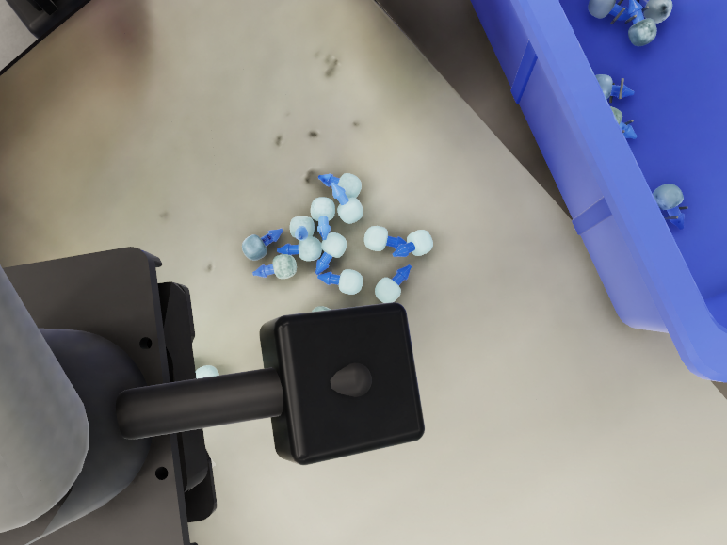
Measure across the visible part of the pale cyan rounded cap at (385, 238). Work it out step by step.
True size ≈ 1.9 cm
Opposite edges: (364, 238), (402, 238)
Apparent size = 402 − 364 = 38 px
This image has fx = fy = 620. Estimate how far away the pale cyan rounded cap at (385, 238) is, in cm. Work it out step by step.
Distance from the camera = focal length × true size / apparent size = 620 × 1.9 / 38 = 31.0 cm
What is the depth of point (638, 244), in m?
0.218
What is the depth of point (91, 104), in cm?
34.4
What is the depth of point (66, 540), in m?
0.189
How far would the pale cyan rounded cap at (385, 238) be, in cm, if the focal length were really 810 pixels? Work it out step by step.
Distance from the camera = focal length × true size / apparent size = 810 × 1.9 / 38 = 40.5 cm
